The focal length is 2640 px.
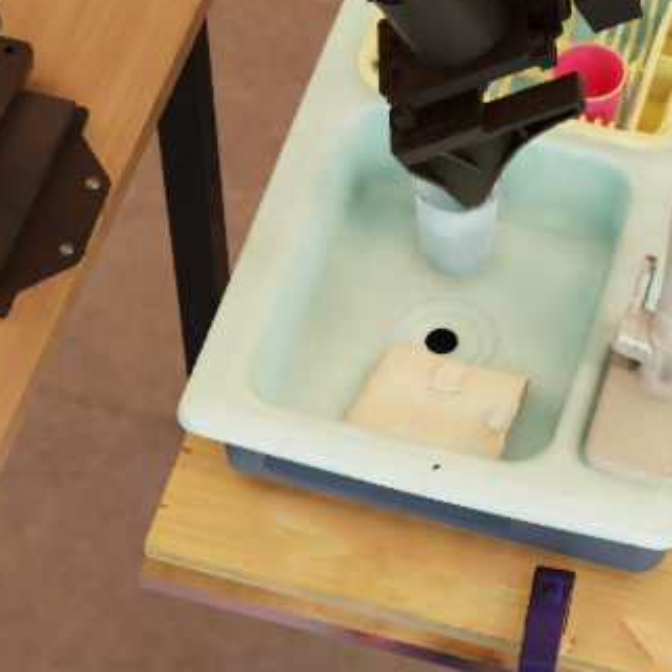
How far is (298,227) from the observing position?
1.425 m

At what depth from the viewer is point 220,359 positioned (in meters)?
1.377

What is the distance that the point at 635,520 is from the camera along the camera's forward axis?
4.322 feet

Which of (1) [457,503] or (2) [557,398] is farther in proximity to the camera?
(2) [557,398]

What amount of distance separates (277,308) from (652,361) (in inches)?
8.16

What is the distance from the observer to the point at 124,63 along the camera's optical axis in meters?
1.631

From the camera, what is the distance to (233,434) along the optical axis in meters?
1.353

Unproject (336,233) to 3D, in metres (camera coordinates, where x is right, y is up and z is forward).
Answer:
(0.000, 0.058, 1.486)

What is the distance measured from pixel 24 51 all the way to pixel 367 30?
0.231 m

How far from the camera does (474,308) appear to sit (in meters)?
1.465

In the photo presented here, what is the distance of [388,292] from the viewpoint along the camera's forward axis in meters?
1.470

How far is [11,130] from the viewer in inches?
62.18

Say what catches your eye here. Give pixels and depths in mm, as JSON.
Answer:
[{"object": "yellow dish rack", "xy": [662, 88], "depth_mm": 1501}]

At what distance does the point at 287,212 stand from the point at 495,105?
169 mm

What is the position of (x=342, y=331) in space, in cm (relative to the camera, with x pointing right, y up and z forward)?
(0.3, 0.2, 145.6)

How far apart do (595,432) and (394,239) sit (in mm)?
209

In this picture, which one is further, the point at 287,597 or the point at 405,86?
the point at 287,597
